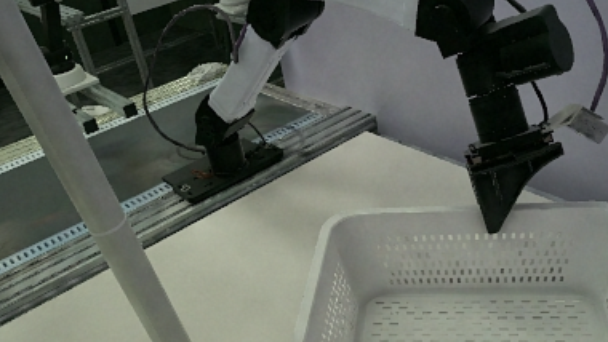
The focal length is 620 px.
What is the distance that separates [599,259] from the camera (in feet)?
2.274

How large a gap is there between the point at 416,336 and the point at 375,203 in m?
0.290

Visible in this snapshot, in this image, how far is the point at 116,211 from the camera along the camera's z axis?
34.9 centimetres

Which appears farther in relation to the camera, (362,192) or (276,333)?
(362,192)

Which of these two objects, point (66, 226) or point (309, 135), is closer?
point (66, 226)

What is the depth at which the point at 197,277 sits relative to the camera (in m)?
0.875

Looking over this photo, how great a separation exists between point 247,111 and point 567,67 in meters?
0.520

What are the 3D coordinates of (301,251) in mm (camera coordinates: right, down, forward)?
(-3, 116, 884)

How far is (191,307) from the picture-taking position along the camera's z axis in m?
0.820

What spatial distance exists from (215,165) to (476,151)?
51.6cm

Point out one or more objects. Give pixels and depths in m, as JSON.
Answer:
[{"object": "white plastic basket", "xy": [351, 235], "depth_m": 0.752}]

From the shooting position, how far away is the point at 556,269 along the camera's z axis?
2.356 feet

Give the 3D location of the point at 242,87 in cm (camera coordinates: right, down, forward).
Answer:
(-9.2, -12.6, 93.8)

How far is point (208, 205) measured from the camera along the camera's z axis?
104.5 cm

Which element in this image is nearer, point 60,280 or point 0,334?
point 0,334

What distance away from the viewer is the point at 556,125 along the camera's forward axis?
2.191 ft

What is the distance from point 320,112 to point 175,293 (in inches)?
21.98

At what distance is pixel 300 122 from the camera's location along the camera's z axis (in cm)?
128.2
